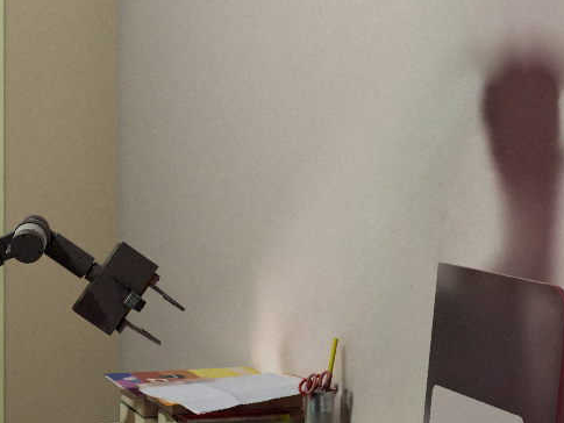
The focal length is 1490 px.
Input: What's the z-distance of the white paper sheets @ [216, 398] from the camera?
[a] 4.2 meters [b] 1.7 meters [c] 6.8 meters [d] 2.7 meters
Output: d
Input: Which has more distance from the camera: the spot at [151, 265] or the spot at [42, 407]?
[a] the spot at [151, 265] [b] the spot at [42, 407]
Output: b
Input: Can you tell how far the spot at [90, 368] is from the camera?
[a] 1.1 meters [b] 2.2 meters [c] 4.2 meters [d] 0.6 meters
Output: c
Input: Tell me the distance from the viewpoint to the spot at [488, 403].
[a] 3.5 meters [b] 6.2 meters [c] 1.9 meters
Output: c
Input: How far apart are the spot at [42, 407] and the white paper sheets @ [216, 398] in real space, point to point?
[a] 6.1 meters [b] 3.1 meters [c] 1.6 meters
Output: c
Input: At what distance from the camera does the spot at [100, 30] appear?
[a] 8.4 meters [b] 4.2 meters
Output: b
